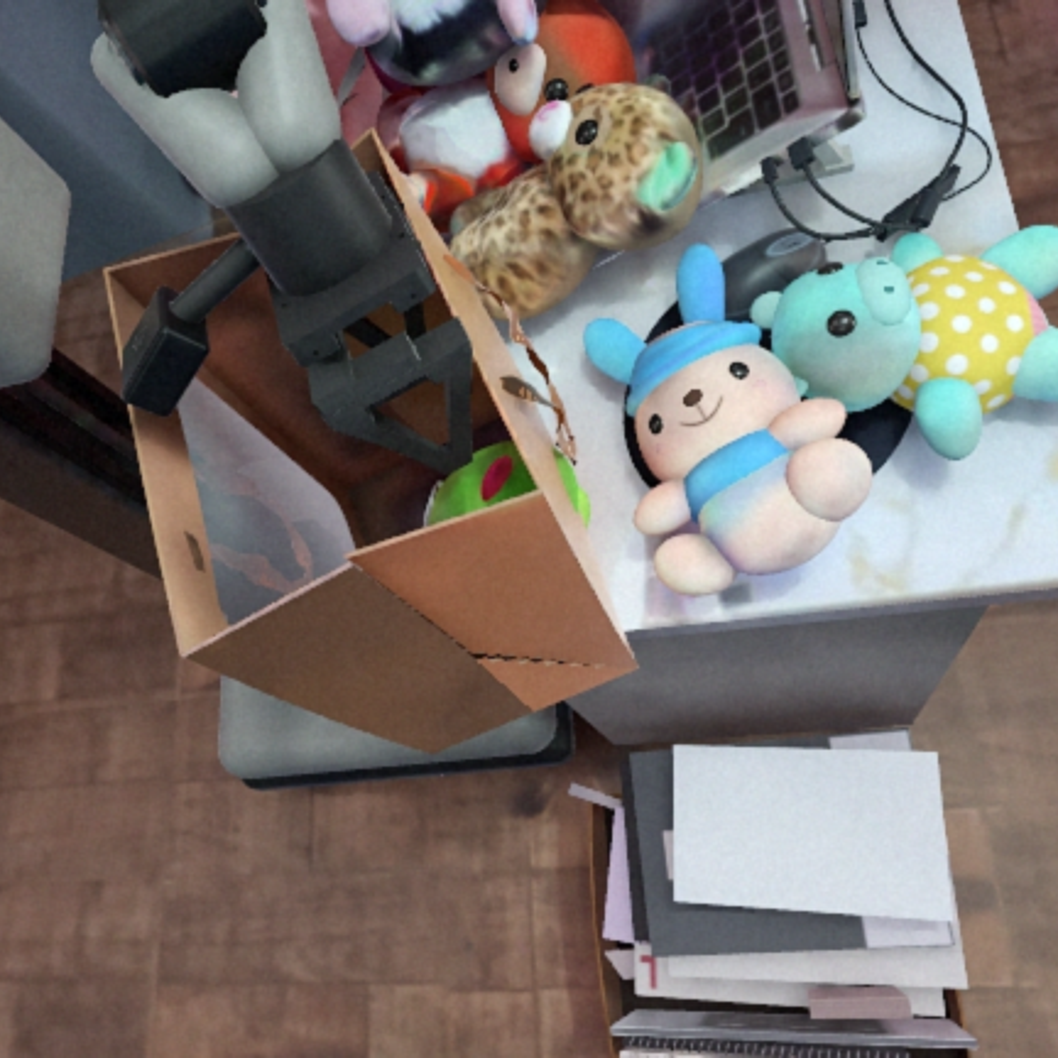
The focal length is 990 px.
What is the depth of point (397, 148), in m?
0.779
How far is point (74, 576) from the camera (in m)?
1.773
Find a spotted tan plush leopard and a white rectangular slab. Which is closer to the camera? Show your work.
Spotted tan plush leopard: at (606, 192), depth ≈ 63.2 cm
White rectangular slab: at (726, 853), depth ≈ 102.9 cm
Comparison: 63.2 < 102.9
Closer: spotted tan plush leopard
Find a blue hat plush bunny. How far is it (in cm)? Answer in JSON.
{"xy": [716, 397], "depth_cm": 58.9}
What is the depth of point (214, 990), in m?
1.440
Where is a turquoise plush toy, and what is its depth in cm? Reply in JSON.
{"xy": [924, 336], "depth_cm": 58.6}
